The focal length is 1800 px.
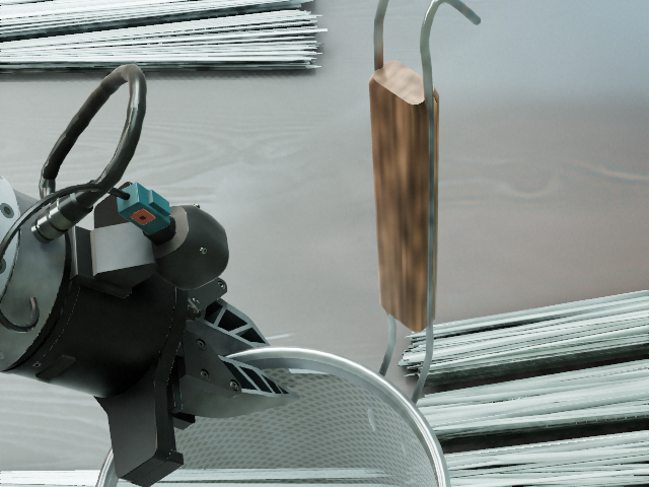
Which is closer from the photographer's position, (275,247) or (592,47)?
(275,247)

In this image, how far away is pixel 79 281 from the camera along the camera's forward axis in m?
0.717

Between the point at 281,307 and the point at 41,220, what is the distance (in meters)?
0.459

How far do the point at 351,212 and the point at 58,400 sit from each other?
242 mm

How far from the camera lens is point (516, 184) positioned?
1230mm

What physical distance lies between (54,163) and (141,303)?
0.082 metres

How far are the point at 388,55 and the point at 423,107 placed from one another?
2.223 feet

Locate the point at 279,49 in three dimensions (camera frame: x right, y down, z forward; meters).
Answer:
(-0.032, -0.139, 1.292)

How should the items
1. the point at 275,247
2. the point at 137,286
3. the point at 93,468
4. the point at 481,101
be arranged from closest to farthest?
the point at 137,286, the point at 93,468, the point at 275,247, the point at 481,101

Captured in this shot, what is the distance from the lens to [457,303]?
3.795 feet

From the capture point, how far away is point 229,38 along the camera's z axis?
1.305 m

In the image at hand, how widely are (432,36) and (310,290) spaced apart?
0.265 metres

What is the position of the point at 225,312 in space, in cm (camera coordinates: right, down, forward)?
(-4.5, 3.2, 81.6)

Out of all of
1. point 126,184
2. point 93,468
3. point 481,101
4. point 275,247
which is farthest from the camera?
point 481,101

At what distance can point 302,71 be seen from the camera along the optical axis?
1299 millimetres

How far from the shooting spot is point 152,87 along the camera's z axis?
1.282m

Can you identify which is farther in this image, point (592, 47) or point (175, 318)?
point (592, 47)

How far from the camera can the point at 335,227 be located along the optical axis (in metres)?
1.197

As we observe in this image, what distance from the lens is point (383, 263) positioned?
2.423ft

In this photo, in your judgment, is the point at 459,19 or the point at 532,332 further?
the point at 459,19

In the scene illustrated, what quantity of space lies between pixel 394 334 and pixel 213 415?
0.292 feet

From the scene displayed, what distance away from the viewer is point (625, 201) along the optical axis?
122.2cm

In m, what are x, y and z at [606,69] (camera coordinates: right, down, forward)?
(0.206, -0.127, 1.311)
